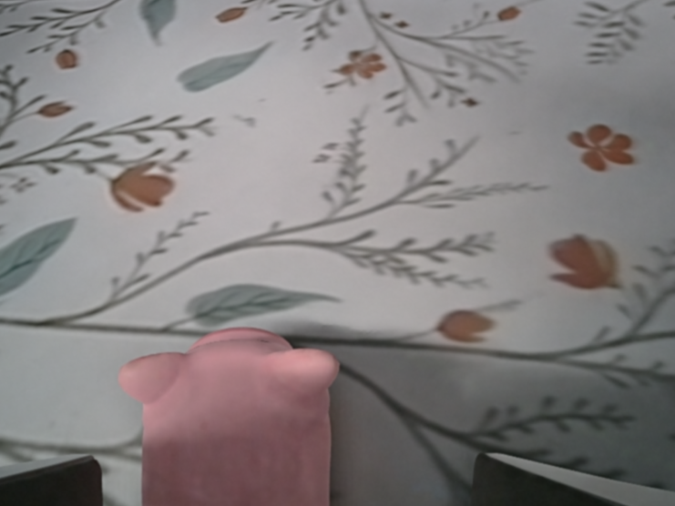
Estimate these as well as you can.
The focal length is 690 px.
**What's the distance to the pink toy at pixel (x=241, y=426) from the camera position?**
approximately 10.1 centimeters

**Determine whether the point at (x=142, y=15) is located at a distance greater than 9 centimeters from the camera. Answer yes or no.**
yes

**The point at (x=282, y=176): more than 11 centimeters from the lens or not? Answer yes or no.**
yes

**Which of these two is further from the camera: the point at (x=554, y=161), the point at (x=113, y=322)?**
the point at (x=554, y=161)

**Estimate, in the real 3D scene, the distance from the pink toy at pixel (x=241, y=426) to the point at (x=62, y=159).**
approximately 10.8 centimeters

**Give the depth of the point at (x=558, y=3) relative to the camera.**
approximately 22.2 centimeters

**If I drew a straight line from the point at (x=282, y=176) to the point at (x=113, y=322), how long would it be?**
approximately 5.6 centimeters

